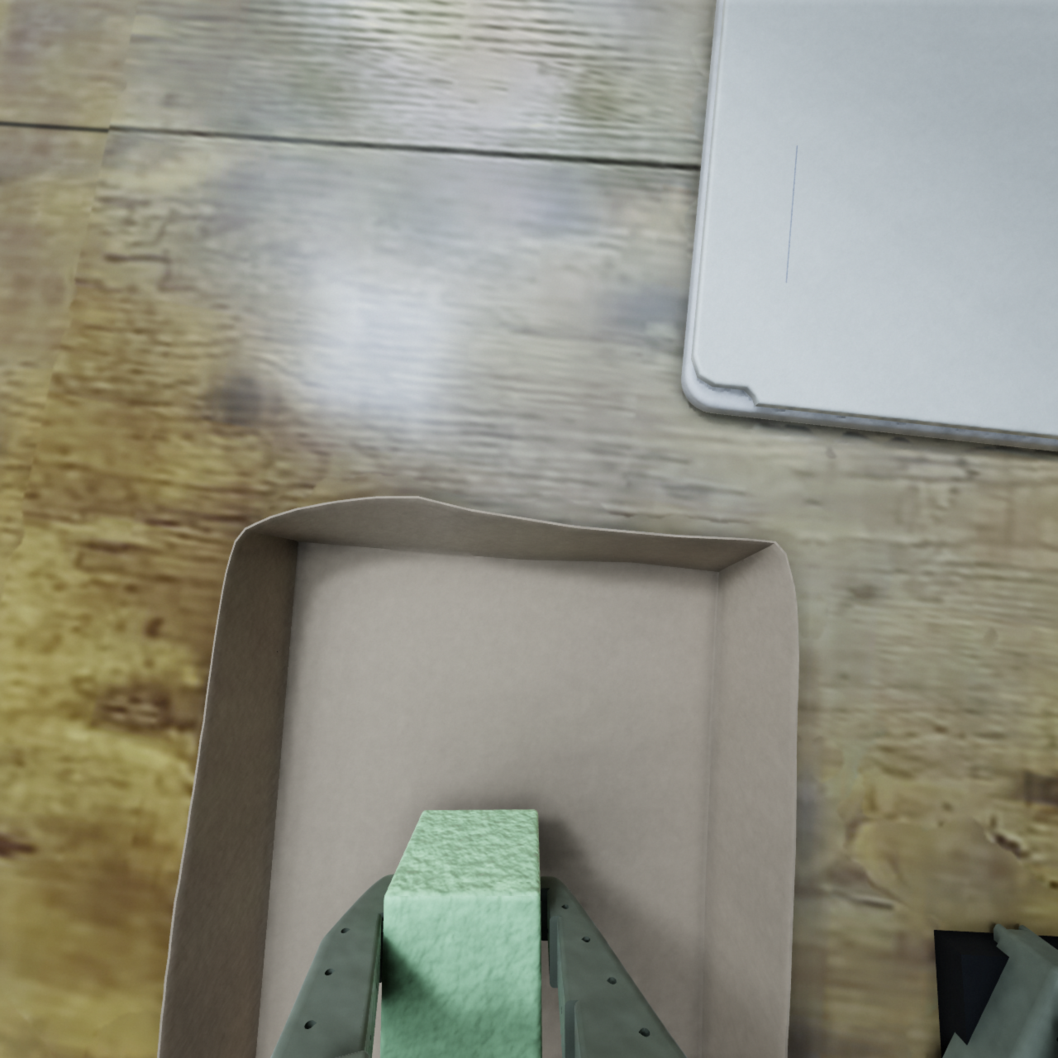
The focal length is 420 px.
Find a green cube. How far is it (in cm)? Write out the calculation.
Location: (474, 873)
Edges: (382, 933), (541, 933)
Apparent size = 541 - 382 = 159 px
Physical size: about 3.4 cm
Depth = focal length * physical size / apparent size = 420 * 3.4 / 159 = 9.0 cm
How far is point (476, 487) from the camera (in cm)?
15.5
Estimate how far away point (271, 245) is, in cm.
16.7
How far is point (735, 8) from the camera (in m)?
0.159
